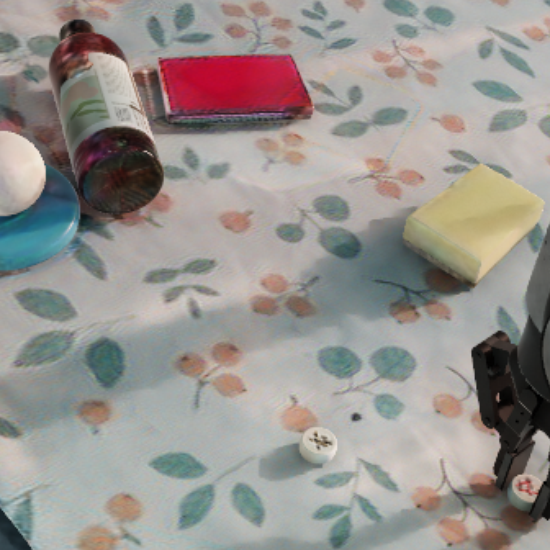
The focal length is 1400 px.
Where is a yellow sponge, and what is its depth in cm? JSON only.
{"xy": [464, 216], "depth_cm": 107.2}
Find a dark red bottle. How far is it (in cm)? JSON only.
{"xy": [79, 81], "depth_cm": 107.4}
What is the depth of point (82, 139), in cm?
103.5
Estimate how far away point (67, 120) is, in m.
1.062
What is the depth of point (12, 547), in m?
0.836
